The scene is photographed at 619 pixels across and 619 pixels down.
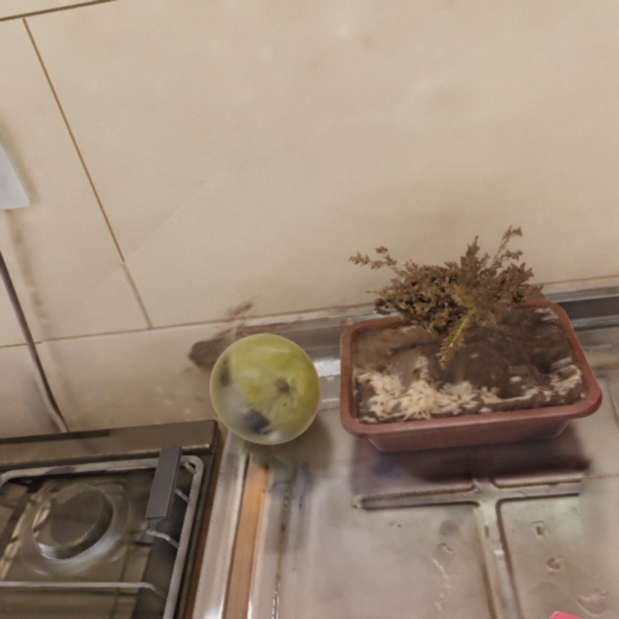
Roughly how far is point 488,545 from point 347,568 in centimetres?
11.6

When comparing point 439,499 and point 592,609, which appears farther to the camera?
point 439,499

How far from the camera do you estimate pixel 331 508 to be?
0.58 metres

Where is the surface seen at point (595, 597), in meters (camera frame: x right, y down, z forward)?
(0.210, 0.212, 0.484)

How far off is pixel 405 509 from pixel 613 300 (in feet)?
1.07

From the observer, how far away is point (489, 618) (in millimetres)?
484

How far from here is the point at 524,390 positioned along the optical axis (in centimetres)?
57.7

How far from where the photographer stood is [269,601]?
0.52 m

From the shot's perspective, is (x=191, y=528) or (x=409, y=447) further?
(x=191, y=528)

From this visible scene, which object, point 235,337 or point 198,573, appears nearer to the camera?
point 198,573

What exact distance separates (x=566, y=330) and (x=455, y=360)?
0.12m

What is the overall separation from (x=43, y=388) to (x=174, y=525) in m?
0.27

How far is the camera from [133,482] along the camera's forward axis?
714 millimetres

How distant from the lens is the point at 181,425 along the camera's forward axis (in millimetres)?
757

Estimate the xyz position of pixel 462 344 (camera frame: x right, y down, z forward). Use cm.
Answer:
(12.2, 2.8, 52.4)

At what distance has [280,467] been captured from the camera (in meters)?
0.63

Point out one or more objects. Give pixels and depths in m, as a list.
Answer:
- green fruit (256, 405): 0.595 m
- brown planter (394, 372): 0.649 m
- dark grey bar (163, 493): 0.649 m
- gas stove (196, 461): 0.710 m

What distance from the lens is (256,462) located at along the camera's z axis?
63.4cm
